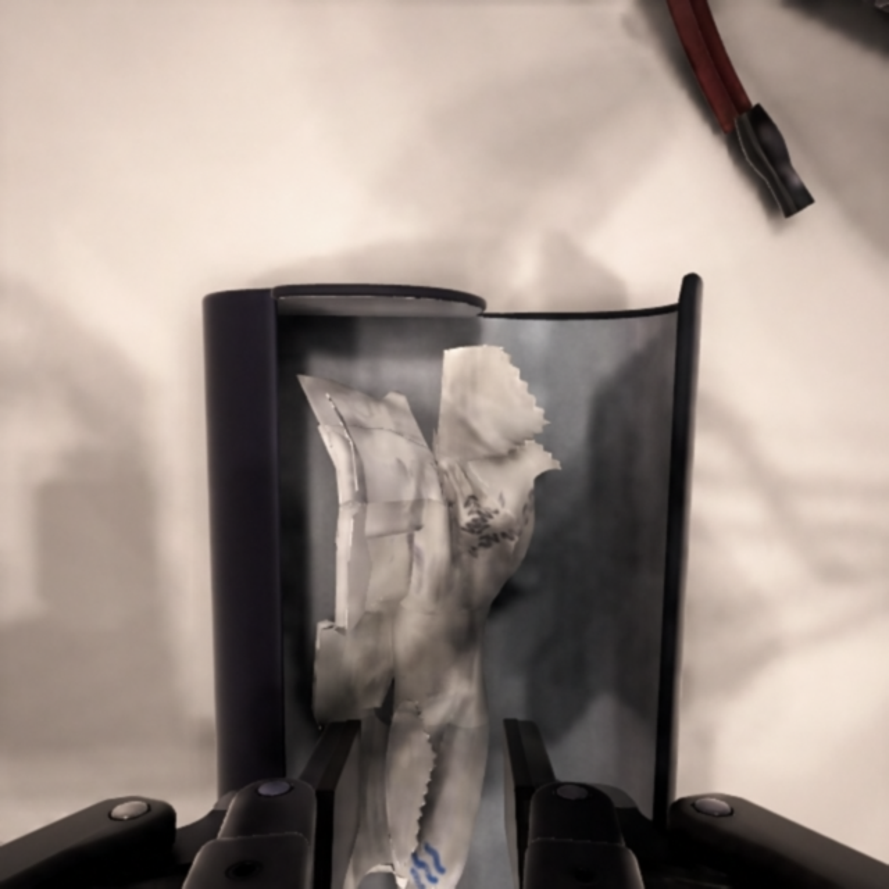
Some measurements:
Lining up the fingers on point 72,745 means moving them 8 cm to the left and 0 cm up.
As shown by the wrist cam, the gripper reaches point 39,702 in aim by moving up.
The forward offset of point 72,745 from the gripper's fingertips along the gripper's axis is 1 cm.
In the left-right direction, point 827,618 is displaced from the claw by 10 cm to the right.
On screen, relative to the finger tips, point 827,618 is higher.
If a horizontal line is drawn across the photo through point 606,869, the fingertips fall above it.
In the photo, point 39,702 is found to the left of the gripper.
